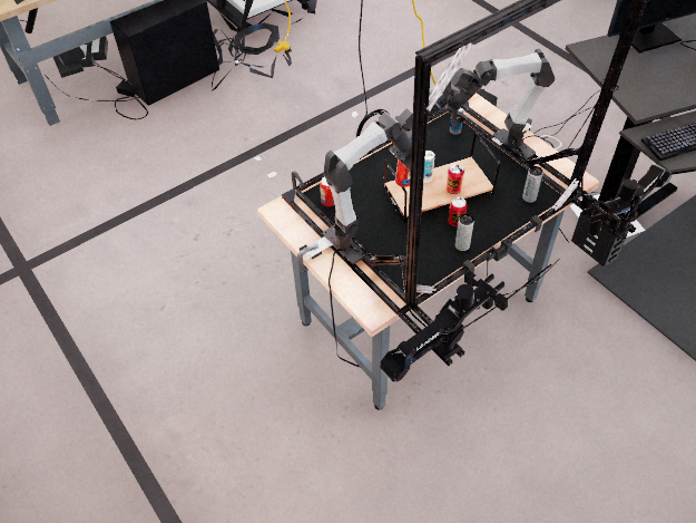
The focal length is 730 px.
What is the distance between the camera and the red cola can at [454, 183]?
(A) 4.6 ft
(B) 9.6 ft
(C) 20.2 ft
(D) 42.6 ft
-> (B) 9.6 ft
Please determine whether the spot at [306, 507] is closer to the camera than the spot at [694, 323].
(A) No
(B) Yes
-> (B) Yes
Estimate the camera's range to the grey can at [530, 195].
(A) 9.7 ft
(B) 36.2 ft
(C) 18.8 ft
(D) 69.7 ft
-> (A) 9.7 ft
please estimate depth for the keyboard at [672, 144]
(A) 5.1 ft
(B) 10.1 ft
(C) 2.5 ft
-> (B) 10.1 ft
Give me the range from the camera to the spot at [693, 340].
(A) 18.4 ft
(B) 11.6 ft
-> (B) 11.6 ft
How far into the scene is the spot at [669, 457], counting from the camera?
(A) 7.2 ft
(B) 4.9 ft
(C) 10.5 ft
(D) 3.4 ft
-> (C) 10.5 ft
